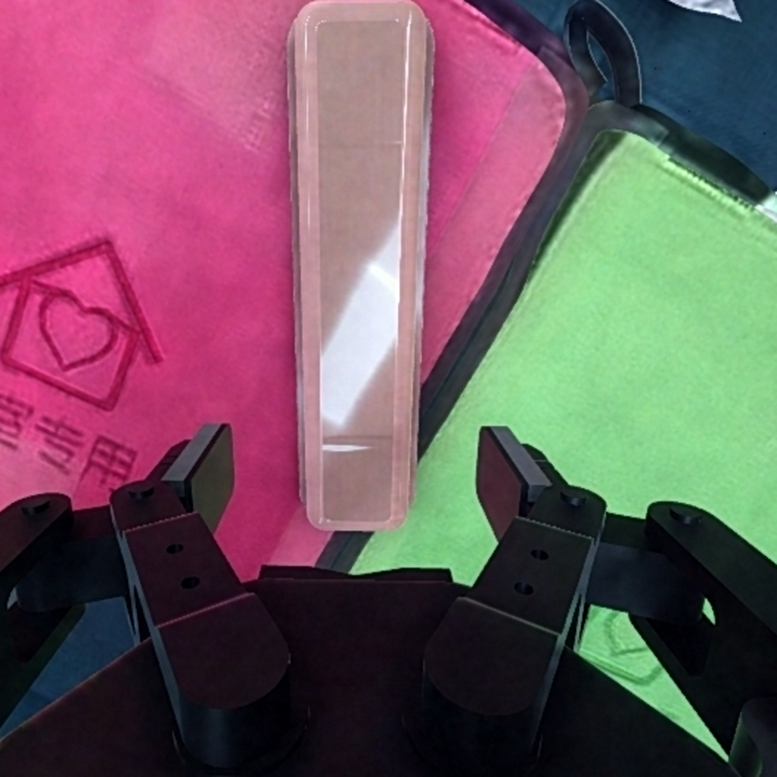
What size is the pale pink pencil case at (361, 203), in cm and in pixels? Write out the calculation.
Physical size ≈ 18.8 cm
Edges: (361, 0), (361, 530)
Size in the image = 530 - 0 = 530 px
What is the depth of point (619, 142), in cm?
19.9
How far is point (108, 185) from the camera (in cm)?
20.8
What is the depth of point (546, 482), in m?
0.113
